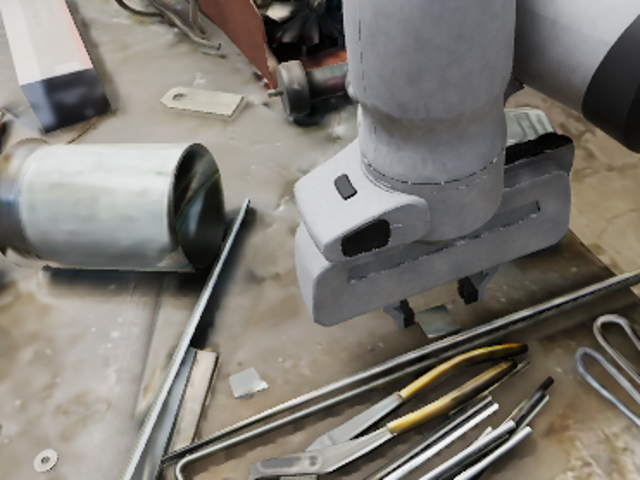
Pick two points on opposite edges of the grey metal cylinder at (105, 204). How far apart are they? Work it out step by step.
True span ≈ 10.6 cm
Edges: (104, 269), (107, 143)
Span in the image = √((107 − 104)² + (269 − 143)²) = 126 px
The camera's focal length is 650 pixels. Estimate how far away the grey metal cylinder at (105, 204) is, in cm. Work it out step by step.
Distance from the camera = focal length × true span ÷ span in the image = 650 × 10.6 ÷ 126 = 54.7 cm
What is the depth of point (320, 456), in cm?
45.7
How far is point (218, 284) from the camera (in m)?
0.581
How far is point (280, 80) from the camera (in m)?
0.703
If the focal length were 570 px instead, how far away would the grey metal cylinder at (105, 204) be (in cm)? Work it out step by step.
Distance from the camera = focal length × true span ÷ span in the image = 570 × 10.6 ÷ 126 = 48.0 cm
